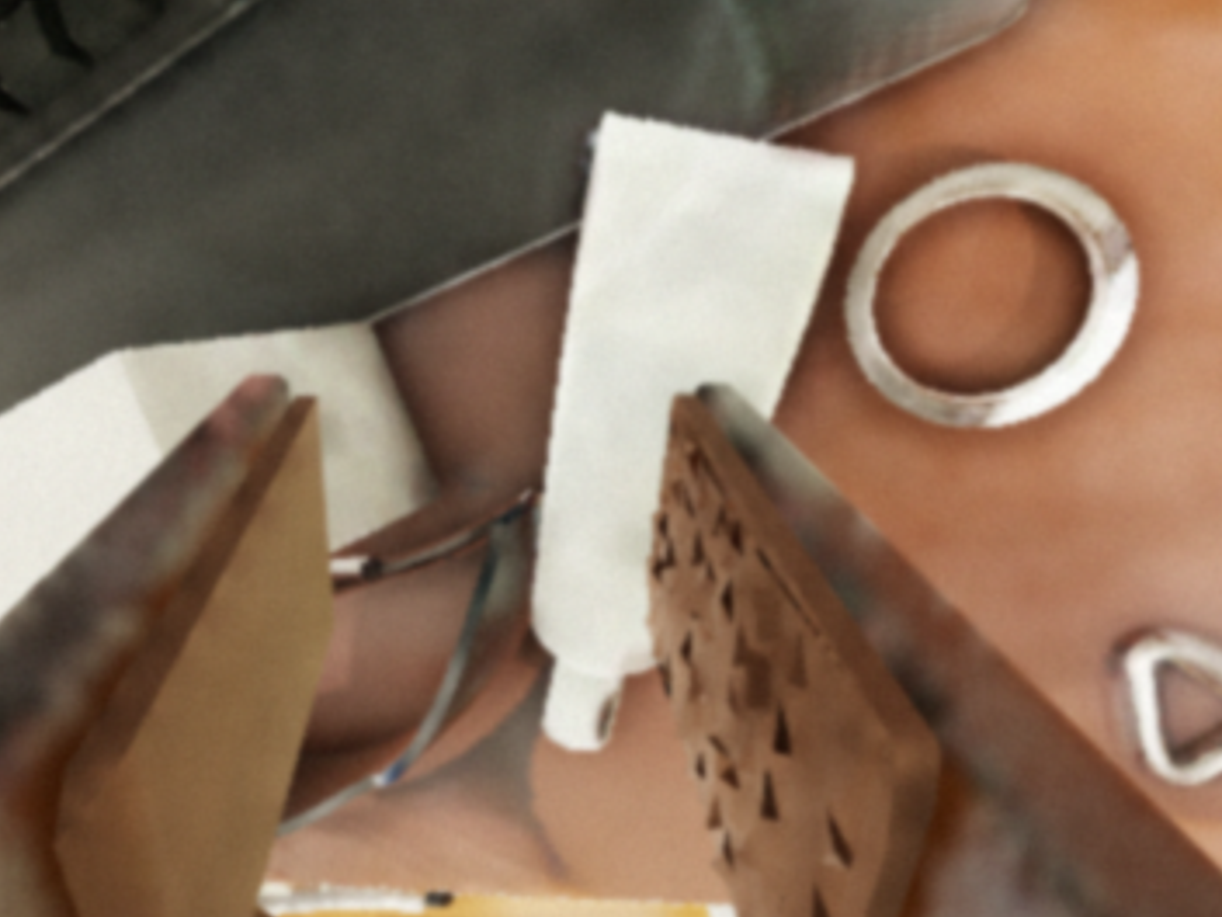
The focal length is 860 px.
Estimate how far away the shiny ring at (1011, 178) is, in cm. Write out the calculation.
True size ~ 4.4 cm
Opposite edges: (992, 164), (992, 422)
Size in pixels = 422 - 164 = 258 px
Distance from the camera = focal length * true size / size in pixels = 860 * 4.4 / 258 = 14.7 cm
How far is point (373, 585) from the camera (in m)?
0.230
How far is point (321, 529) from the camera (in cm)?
7.8
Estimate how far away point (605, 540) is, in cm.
17.1
